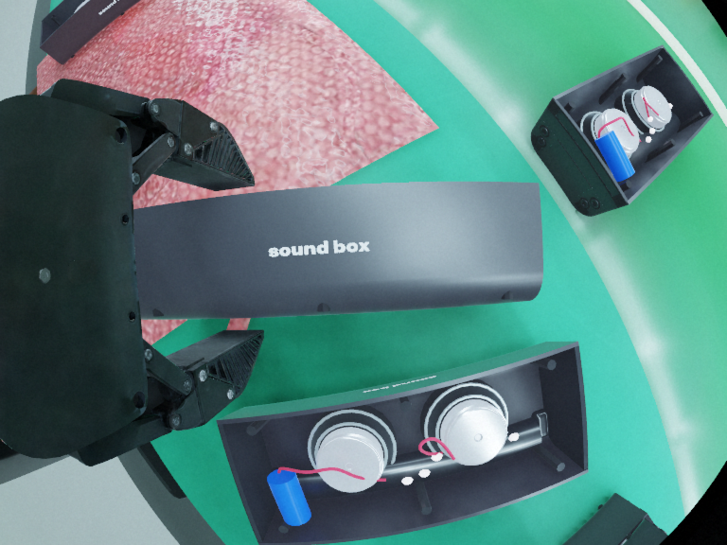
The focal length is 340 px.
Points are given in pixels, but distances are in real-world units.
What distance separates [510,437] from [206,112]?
13.69 inches

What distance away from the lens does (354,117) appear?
0.824 feet

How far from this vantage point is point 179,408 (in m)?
0.104

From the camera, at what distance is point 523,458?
205 millimetres

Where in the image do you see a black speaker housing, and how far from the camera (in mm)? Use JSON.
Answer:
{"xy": [300, 275], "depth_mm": 153}

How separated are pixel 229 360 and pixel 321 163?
0.163 meters

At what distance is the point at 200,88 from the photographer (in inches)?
10.26

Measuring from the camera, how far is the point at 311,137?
250 mm

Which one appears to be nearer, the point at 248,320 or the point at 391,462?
the point at 391,462

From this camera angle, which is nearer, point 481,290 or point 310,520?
point 481,290

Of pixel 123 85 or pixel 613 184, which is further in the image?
pixel 123 85

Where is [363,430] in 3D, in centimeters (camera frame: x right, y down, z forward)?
(0.0, 10.1, 20.2)

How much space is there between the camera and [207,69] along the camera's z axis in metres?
0.263

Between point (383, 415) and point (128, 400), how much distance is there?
0.618ft

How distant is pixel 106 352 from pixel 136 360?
0.011 m

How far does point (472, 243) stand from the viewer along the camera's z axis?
0.501ft

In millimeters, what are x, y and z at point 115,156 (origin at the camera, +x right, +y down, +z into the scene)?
(-61, -28, 65)

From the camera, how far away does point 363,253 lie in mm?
152
